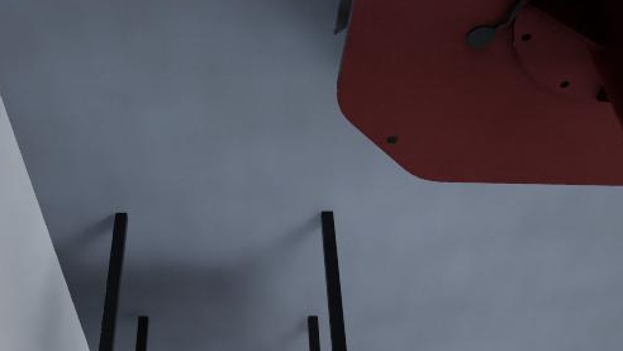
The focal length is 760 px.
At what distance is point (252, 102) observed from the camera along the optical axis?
3.859 feet

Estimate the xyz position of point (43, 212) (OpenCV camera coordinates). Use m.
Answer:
(-0.493, 0.067, 1.348)

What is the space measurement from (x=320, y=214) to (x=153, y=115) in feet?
1.25

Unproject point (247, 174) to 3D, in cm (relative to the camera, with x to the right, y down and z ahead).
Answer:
(-11.1, -0.2, 130.4)

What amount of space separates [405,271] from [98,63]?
2.549ft

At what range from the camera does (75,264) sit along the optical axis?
148.0 cm

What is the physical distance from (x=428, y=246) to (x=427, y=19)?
0.78m

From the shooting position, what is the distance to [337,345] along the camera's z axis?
1.22 m

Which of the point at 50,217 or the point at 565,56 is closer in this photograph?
the point at 565,56

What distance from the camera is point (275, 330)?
1.72 m

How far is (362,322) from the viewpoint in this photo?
1716 millimetres

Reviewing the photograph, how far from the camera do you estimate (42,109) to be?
1154mm

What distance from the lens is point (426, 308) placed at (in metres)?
1.68

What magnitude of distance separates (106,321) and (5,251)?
0.666ft

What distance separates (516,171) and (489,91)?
0.15 meters

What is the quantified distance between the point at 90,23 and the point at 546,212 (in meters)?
0.88

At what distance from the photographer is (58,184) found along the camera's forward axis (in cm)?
129.1

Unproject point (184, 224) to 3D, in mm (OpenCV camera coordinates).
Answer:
(-239, 93, 1403)

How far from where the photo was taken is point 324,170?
131.0 cm
